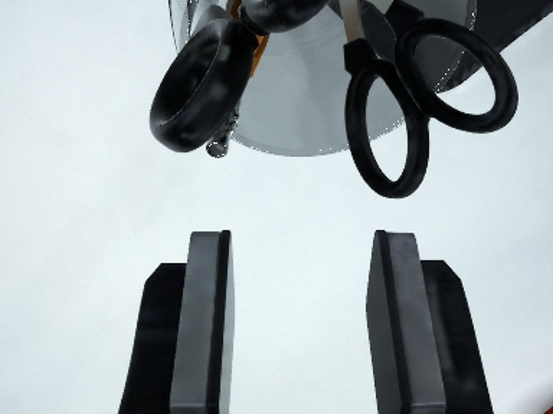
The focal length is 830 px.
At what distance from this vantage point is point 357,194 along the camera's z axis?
0.428 m

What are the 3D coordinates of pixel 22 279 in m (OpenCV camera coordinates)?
(-0.125, 0.036, 0.409)

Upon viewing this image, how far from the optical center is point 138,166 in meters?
0.379

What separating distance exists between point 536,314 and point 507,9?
25.1 cm

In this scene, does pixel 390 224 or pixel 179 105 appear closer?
pixel 179 105

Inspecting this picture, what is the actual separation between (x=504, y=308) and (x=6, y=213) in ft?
1.048

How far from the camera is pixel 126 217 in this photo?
1.306 feet

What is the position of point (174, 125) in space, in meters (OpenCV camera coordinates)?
(-0.020, -0.016, 0.165)

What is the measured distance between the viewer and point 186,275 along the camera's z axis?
0.417ft

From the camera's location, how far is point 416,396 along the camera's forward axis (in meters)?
0.110

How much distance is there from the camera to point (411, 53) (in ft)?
0.728

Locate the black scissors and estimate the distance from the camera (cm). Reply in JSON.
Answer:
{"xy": [205, 56], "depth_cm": 19.8}

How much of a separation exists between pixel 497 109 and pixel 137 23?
0.175 m

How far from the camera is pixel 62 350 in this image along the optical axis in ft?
1.484

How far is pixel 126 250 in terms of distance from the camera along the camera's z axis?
0.413 m

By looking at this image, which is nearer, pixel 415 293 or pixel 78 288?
pixel 415 293

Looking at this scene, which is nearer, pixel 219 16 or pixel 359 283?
pixel 219 16

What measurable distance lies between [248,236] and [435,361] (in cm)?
31.7
